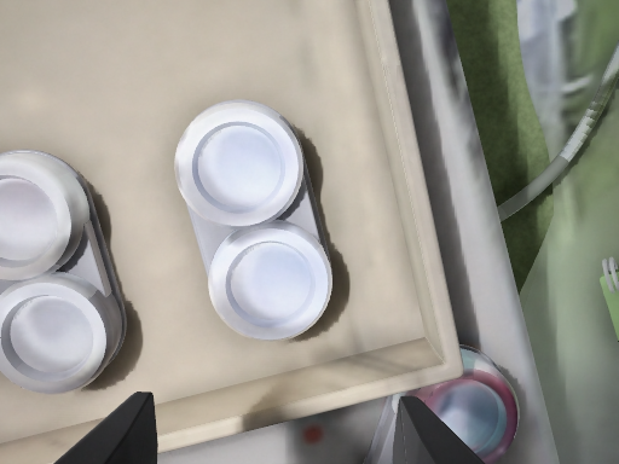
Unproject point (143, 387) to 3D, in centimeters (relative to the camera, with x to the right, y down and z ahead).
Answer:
(-4.2, 3.9, 16.8)

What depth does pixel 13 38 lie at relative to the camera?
15.2 centimetres

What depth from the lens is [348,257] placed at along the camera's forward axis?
0.166 meters

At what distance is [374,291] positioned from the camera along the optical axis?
0.551ft

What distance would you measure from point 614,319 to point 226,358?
164 millimetres

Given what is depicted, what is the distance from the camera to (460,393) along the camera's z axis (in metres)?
0.168

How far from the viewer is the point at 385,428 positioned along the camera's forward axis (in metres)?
0.175

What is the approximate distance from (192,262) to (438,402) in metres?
0.070

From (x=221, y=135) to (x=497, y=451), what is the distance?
4.03 inches

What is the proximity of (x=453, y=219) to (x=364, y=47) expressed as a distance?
4.8cm

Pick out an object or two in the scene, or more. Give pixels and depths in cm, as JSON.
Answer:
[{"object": "grey-white cable", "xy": [608, 87], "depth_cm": 27.6}]

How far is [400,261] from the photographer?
16.7 cm

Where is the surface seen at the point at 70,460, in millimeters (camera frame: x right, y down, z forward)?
(-30, 28, 83)

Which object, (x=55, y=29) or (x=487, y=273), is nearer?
(x=55, y=29)

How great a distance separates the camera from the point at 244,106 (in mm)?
145

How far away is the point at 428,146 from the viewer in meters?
0.167

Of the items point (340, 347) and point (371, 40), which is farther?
point (340, 347)

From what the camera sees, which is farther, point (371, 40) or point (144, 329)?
point (144, 329)
